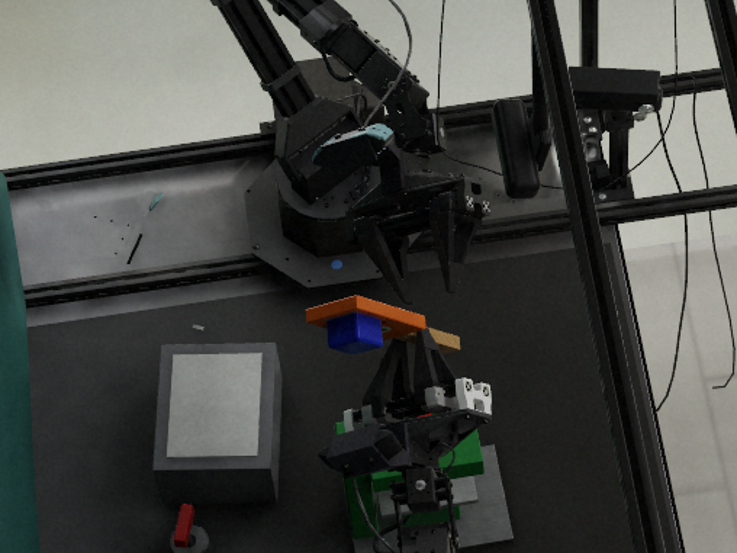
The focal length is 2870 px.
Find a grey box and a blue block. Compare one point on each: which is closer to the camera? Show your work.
Grey box: at (174, 481), depth ~ 316.2 cm
Blue block: at (354, 338), depth ~ 276.0 cm
Comparison: 276.0 < 316.2
Closer: blue block
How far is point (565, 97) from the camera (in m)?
2.224
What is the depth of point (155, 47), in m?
3.661
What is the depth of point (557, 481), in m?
3.187
